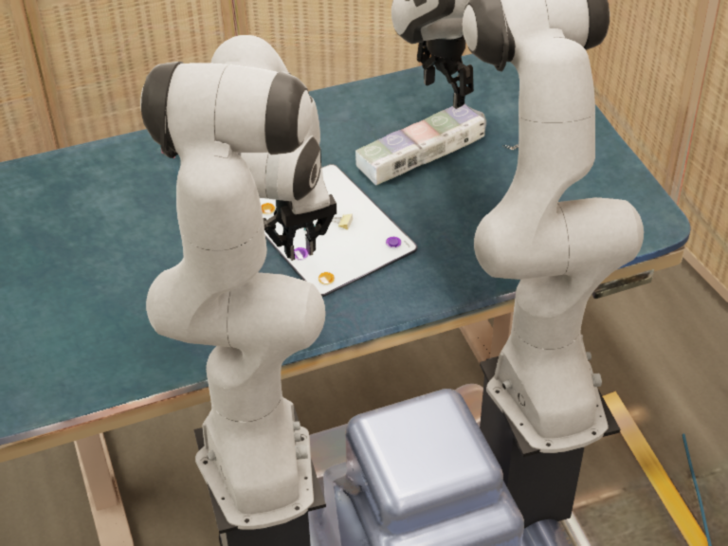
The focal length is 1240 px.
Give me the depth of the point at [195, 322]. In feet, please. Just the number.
5.7
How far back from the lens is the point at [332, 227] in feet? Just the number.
7.8
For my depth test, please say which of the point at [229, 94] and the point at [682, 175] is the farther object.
point at [682, 175]
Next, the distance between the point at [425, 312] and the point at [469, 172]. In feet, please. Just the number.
1.3
